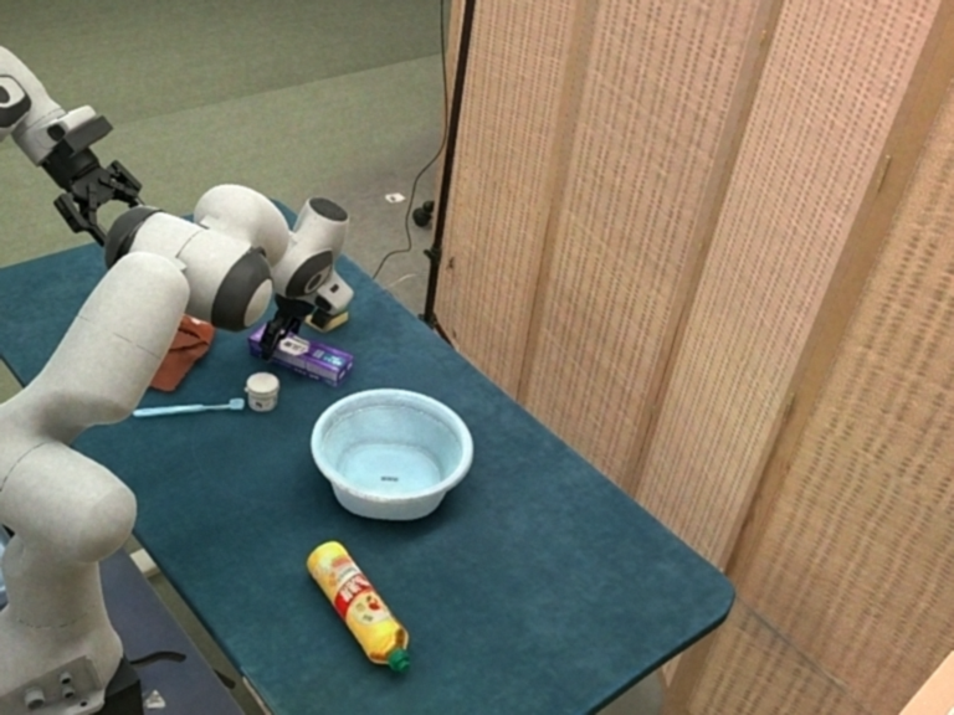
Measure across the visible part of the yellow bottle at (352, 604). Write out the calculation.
Actual span ≈ 5.8 cm
Opposite edges: (340, 614), (374, 589)
Apparent span = √((374 − 340)² + (614 − 589)²) = 42 px
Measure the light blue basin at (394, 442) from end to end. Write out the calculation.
Actual span ≈ 25.4 cm
Opposite edges: (313, 454), (473, 454)
Apparent span = 473 − 313 = 160 px
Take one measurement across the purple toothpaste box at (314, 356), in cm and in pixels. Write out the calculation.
Actual span ≈ 6.9 cm
Opposite edges: (307, 377), (320, 342)
Apparent span = √((320 − 307)² + (377 − 342)²) = 37 px
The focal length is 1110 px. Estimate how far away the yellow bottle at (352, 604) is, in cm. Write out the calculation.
Distance = focal length × actual span / apparent span = 1110 × 5.8 / 42 = 153.3 cm
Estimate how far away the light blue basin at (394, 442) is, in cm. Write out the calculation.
Distance = focal length × actual span / apparent span = 1110 × 25.4 / 160 = 176.2 cm
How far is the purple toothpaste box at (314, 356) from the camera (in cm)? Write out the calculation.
Distance = focal length × actual span / apparent span = 1110 × 6.9 / 37 = 207.0 cm
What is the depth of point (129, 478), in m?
1.773
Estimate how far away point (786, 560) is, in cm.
203.5
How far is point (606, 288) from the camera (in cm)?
261.2
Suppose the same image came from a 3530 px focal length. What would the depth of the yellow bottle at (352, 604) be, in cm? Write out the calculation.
Distance = focal length × actual span / apparent span = 3530 × 5.8 / 42 = 487.5 cm
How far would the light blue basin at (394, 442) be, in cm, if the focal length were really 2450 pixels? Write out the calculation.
Distance = focal length × actual span / apparent span = 2450 × 25.4 / 160 = 388.9 cm
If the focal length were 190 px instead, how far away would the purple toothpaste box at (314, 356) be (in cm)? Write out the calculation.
Distance = focal length × actual span / apparent span = 190 × 6.9 / 37 = 35.4 cm
